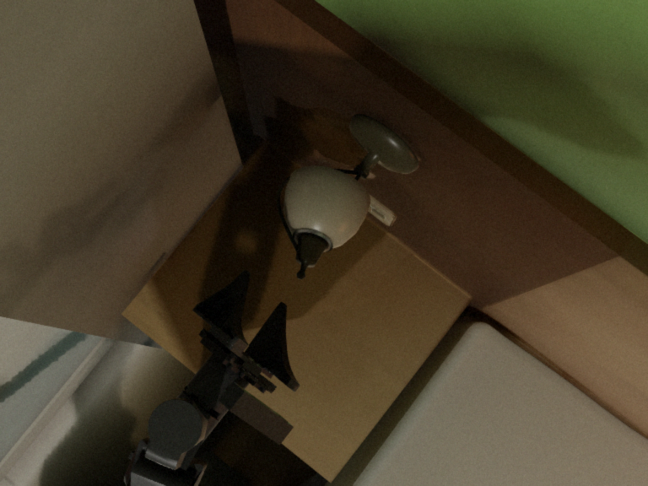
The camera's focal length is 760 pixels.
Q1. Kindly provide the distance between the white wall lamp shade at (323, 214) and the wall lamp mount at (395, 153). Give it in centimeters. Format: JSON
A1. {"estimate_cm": 12}

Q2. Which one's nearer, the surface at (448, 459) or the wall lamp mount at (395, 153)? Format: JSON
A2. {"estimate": "wall lamp mount at (395, 153)"}

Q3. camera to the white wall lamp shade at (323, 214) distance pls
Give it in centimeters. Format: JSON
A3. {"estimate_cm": 94}

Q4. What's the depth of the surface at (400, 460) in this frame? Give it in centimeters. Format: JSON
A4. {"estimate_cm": 135}

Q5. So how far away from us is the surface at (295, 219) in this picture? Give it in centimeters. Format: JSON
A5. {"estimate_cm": 96}

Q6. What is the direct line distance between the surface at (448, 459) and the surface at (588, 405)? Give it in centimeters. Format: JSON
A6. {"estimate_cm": 27}

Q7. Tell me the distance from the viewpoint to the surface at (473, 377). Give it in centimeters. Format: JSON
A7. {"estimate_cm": 138}

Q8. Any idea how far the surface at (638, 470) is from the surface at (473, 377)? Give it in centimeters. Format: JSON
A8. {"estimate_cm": 33}

